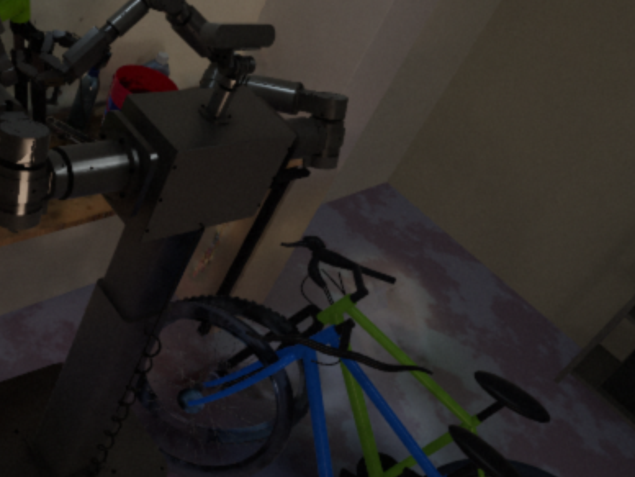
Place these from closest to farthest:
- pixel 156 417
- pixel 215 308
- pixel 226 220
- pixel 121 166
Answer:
pixel 121 166, pixel 226 220, pixel 215 308, pixel 156 417

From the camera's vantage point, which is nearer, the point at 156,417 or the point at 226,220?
the point at 226,220

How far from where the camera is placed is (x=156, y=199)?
4.620 feet

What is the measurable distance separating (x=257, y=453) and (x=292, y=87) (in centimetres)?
133.6

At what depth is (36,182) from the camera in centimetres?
122.0

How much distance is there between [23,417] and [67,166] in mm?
1121

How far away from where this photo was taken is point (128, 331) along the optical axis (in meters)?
1.724

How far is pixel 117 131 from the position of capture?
136.8 cm

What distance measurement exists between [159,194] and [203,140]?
12.7cm

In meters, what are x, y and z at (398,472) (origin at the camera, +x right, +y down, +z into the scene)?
(0.259, 0.770, 2.699)

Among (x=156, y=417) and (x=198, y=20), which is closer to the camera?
(x=198, y=20)

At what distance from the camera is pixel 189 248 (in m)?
1.626

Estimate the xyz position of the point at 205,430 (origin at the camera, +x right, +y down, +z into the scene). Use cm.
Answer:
(-40.8, 69.3, 285.5)

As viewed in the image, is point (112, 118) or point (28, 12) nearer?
point (112, 118)

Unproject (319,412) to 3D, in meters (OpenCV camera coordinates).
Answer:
(0.003, 0.526, 2.439)

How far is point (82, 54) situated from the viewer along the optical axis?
1.663 meters

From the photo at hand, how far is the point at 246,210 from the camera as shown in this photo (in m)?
1.658

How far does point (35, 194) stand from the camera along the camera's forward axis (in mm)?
1229

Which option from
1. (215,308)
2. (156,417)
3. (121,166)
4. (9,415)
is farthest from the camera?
(156,417)

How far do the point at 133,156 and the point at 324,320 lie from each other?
1.312 m

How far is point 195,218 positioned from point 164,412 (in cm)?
146.4

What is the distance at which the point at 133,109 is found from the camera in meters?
1.404

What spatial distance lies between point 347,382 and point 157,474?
2.309ft
